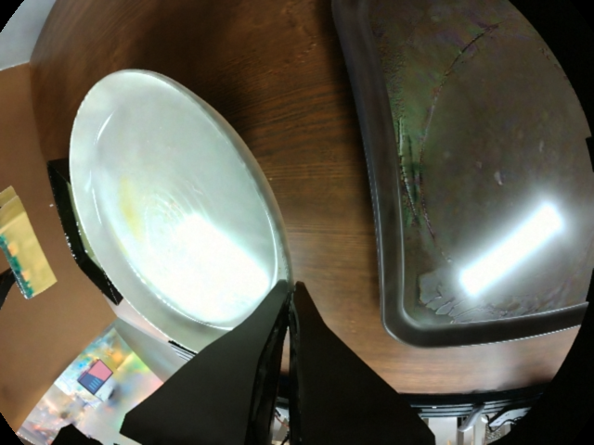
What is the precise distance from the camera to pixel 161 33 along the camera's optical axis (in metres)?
0.14

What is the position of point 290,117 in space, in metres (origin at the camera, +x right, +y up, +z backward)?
(-0.005, 0.069, -0.148)

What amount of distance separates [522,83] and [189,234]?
0.699 ft

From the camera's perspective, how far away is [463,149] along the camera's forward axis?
0.381 feet

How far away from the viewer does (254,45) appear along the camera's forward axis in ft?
0.43

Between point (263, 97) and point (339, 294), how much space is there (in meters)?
0.17

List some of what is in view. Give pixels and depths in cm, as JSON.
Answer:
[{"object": "white plate", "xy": [187, 271], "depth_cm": 13.9}]

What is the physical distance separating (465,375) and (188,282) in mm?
316

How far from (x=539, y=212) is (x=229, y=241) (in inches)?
7.91

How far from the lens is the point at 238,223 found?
0.349ft

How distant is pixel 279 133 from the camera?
0.512 feet

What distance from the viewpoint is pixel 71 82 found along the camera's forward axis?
0.21 meters

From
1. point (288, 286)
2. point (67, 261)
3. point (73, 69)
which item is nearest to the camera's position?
point (288, 286)

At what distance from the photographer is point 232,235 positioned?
0.11 metres

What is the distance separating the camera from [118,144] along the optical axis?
0.376ft

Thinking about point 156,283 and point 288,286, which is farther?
point 156,283

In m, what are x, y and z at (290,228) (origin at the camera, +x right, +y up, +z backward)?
(-0.005, -0.005, -0.189)

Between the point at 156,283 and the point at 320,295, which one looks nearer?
the point at 156,283
